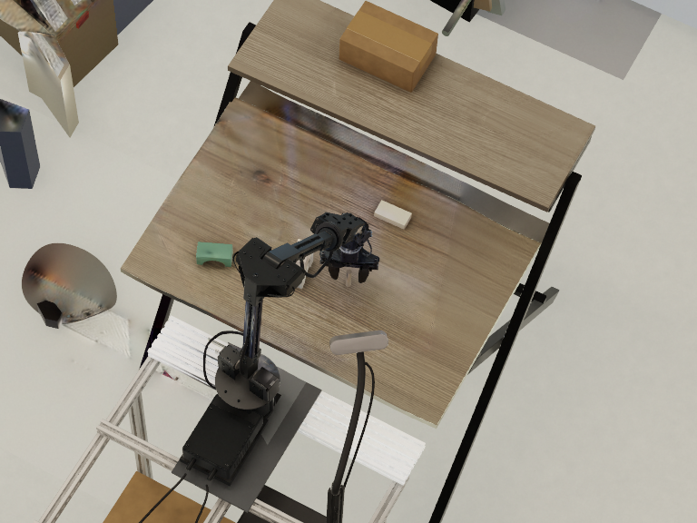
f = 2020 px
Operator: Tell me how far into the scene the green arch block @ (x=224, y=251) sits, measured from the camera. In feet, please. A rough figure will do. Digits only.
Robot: 12
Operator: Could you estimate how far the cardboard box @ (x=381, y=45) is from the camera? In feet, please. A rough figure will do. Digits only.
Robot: 12
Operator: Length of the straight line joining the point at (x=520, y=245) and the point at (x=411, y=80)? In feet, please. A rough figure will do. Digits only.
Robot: 1
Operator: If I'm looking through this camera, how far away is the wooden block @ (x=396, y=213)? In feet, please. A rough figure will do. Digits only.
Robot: 12
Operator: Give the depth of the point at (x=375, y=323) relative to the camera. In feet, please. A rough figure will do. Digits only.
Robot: 12
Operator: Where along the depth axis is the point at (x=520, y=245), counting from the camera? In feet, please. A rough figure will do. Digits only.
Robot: 12
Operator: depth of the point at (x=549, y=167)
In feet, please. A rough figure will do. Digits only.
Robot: 12
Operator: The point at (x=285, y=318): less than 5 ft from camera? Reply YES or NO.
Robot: NO
